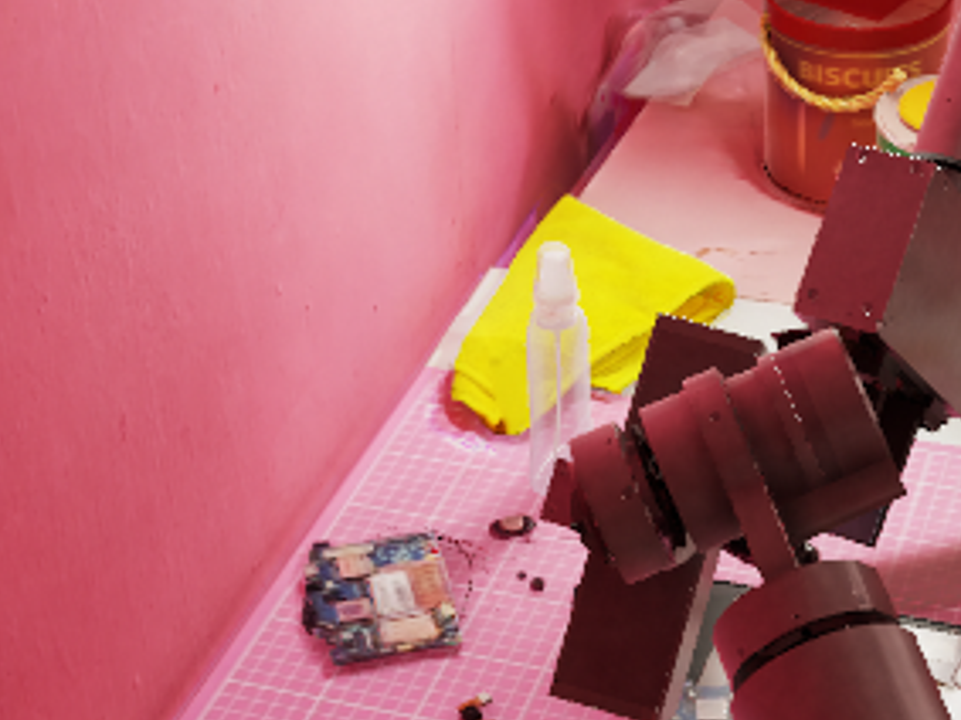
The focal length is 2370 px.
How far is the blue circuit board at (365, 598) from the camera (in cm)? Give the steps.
Actual size ≈ 7.7 cm
Edges: (302, 606), (451, 588)
Size in pixels = sqrt((451 - 302)^2 + (606 - 588)^2) = 150 px
Distance from the camera = focal length * actual size / size in pixels = 2370 * 7.7 / 150 = 121.7 cm
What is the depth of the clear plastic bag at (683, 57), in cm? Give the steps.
Actual size ≈ 6.5 cm
Edges: (654, 14), (702, 86)
Size in pixels = sqrt((702 - 654)^2 + (86 - 14)^2) = 87 px
Distance from the camera = focal length * actual size / size in pixels = 2370 * 6.5 / 87 = 177.1 cm
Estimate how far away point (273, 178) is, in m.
1.212
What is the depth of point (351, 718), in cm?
116.4
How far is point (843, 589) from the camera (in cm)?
71.8
